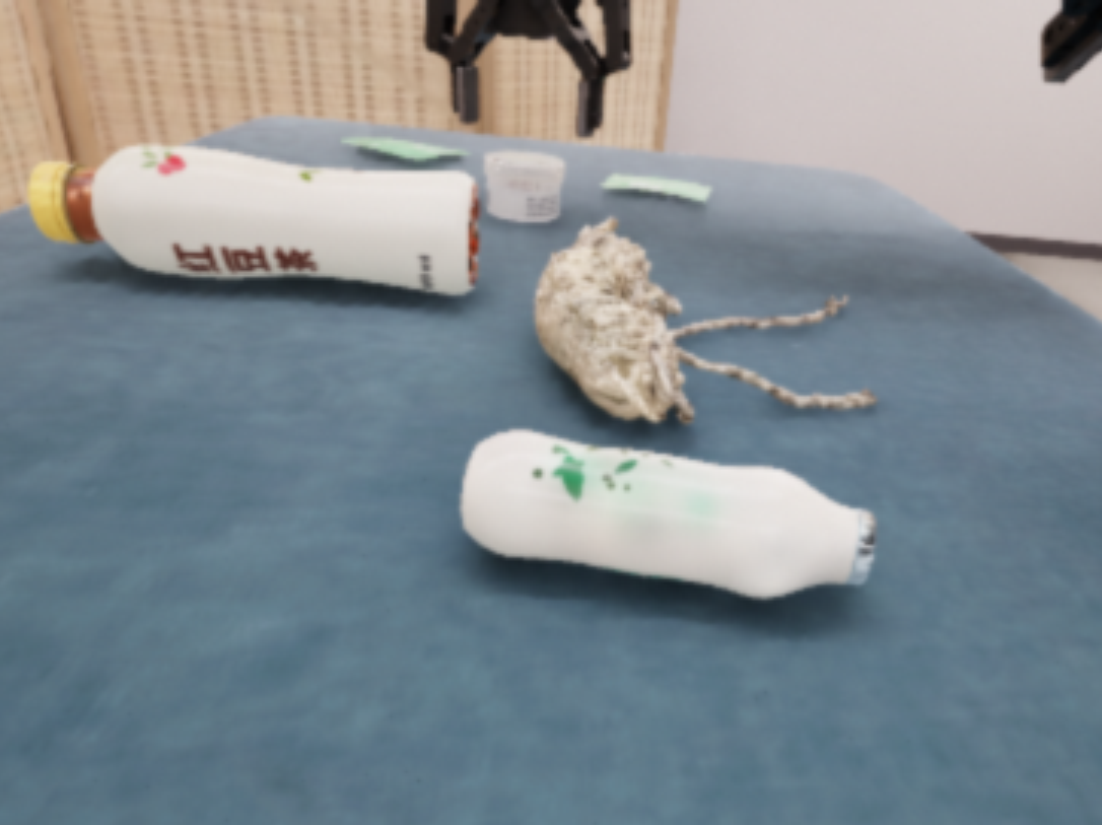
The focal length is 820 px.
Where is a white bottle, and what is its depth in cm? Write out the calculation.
Pixel: (308, 208)
Endpoints: (61, 202), (477, 231)
Apparent size = sqrt((477 - 61)^2 + (231 - 202)^2) = 417 px
Real size: about 20.5 cm
Depth = focal length * real size / apparent size = 820 * 20.5 / 417 = 40.3 cm
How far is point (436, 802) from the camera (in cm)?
17.5
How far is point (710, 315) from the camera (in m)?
0.47
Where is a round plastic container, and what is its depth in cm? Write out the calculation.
Pixel: (543, 199)
Endpoints: (487, 197), (559, 204)
Apparent size = sqrt((559 - 487)^2 + (204 - 197)^2) = 72 px
Real size: about 5.3 cm
Depth = focal length * real size / apparent size = 820 * 5.3 / 72 = 60.4 cm
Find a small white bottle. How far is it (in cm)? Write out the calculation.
Pixel: (573, 485)
Endpoints: (463, 487), (854, 546)
Apparent size = sqrt((854 - 463)^2 + (546 - 487)^2) = 395 px
Real size: about 11.2 cm
Depth = focal length * real size / apparent size = 820 * 11.2 / 395 = 23.3 cm
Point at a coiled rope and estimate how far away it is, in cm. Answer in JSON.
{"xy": [579, 315], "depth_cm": 33.9}
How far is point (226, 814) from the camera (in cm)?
16.8
